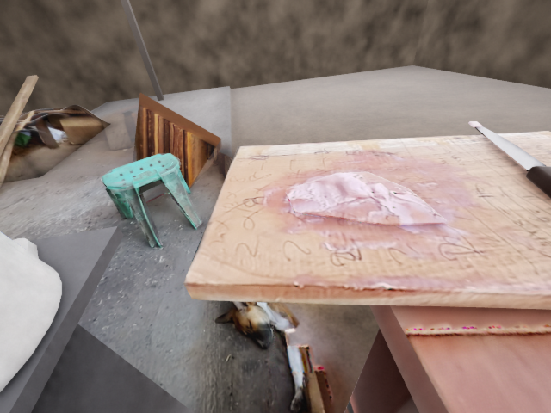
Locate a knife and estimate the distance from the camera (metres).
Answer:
(541, 175), 0.174 metres

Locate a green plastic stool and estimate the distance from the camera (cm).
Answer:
[151, 175], 125.8 cm

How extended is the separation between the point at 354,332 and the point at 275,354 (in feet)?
1.030

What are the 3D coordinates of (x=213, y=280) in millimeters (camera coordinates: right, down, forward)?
(-37, 45, 137)

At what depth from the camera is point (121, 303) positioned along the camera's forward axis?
1017 mm

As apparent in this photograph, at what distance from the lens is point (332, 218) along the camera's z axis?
172mm

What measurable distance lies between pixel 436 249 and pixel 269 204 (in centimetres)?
12.0

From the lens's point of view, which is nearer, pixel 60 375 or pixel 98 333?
pixel 60 375

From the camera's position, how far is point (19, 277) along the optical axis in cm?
14.1

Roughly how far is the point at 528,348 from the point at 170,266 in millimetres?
1258

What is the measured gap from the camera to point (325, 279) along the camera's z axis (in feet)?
0.431

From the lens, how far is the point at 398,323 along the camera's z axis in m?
0.128

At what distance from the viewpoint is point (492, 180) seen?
0.192 m

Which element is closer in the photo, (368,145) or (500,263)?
(500,263)

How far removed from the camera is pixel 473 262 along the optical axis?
131mm

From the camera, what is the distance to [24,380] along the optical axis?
0.120 m

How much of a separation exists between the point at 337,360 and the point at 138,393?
2.397 ft

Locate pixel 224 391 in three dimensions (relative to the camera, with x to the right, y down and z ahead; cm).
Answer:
(-16.4, 59.3, 73.0)

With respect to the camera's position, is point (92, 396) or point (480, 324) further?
point (92, 396)
